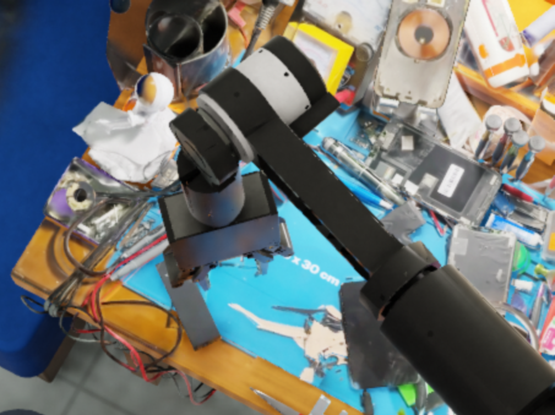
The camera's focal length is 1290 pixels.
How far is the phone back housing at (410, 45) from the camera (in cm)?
127.3
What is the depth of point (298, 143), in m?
0.888
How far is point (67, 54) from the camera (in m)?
1.687
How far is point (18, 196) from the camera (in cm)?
162.3
